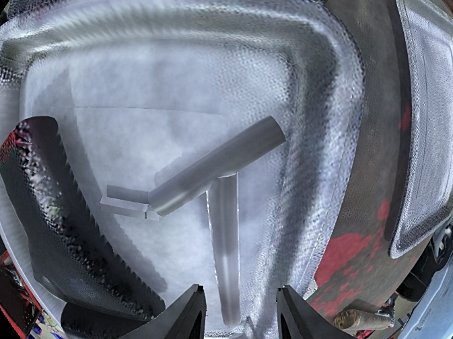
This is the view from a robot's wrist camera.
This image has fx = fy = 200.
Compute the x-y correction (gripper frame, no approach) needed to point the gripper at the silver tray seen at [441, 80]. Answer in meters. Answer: Move the gripper 0.230 m to the right and 0.141 m up.
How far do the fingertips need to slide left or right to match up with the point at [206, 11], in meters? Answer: Close to 0.015 m to the left.
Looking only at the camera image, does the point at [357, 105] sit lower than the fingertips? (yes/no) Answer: No.
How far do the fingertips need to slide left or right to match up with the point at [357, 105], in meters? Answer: Close to 0.054 m to the right.
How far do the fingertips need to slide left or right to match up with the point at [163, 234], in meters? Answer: Close to 0.054 m to the left.
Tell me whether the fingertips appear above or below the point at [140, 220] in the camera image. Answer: The fingertips appear below the point at [140, 220] in the camera image.
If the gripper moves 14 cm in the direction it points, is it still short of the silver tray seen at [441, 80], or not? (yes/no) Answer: No.
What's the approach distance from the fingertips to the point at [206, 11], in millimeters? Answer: About 17 mm along the axis.
